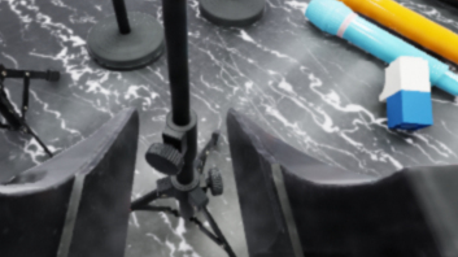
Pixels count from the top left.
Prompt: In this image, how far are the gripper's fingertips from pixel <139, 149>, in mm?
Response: 230 millimeters.

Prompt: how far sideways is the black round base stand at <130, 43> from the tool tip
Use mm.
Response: Left 75 millimeters.

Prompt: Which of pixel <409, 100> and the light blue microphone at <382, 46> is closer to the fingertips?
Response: Pixel <409, 100>.

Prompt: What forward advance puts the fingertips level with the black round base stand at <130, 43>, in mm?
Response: 242 millimeters.

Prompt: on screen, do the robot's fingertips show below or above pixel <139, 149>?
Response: Above.

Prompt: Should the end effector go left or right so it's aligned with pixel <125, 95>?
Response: Left.

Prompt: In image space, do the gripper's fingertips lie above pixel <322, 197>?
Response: Yes.

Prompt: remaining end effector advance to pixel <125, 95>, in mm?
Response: 165 millimeters.

